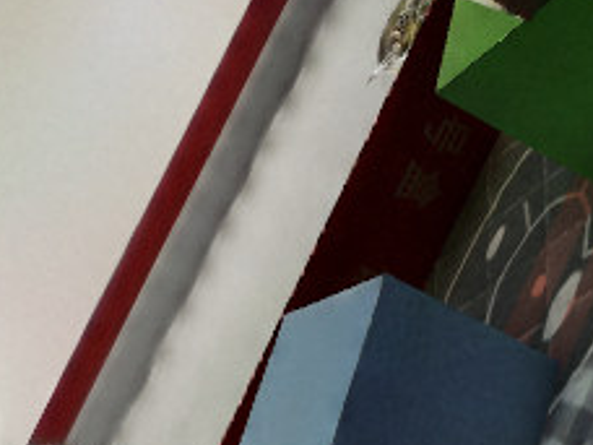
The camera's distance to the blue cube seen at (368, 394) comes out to 0.398 m.
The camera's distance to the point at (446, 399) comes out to 0.408 m.
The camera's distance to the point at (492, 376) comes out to 0.416 m.
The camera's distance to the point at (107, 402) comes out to 0.751 m.
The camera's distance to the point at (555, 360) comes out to 0.427 m.
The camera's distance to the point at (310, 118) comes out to 0.705 m.
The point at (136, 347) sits 0.752 m from the camera.
